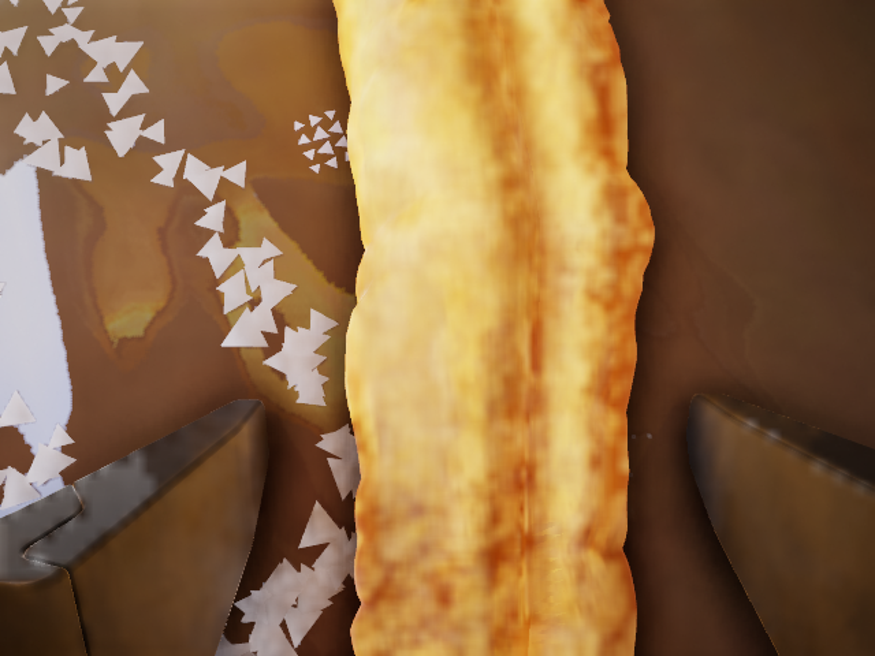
Please report the up or down distance, in the wrist camera image, between the gripper's pointing line and the surface at column 778, row 82. (Unit: cm) Answer: 5.0 up
Would moving the gripper 3 centimeters in its pointing direction leave it still before the surface at column 874, row 8? Reply YES or NO. Answer: YES.
From this vantage point, how far off is the surface at column 0, row 2? (Unit: cm) Just the number. Answer: 13.3
depth of the surface at column 778, row 82
(Unit: cm) Just the number. Answer: 12.8
Work out how much the end effector should move sideways and vertically to point at the surface at column 0, row 2. (Unit: cm) Answer: 8.6 left; 6.4 up
